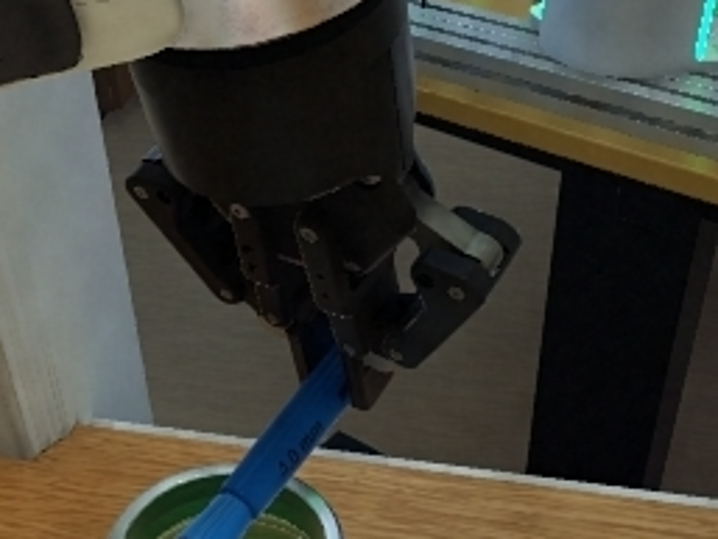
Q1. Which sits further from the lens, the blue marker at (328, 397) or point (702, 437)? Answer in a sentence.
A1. Measured from the camera, the farther of point (702, 437) and the blue marker at (328, 397) is point (702, 437).

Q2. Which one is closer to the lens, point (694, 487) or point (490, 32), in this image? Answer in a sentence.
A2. Of point (694, 487) and point (490, 32), the shallower in depth is point (490, 32).

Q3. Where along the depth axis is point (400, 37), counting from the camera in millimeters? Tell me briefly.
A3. The range from the camera to point (400, 37) is 300 millimetres.

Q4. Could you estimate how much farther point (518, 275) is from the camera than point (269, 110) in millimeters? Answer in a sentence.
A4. Along the viewing axis, point (518, 275) lies beyond point (269, 110) by 1759 millimetres.

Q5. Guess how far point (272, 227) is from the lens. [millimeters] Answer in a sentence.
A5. Seen from the camera, point (272, 227) lies at a depth of 356 millimetres.

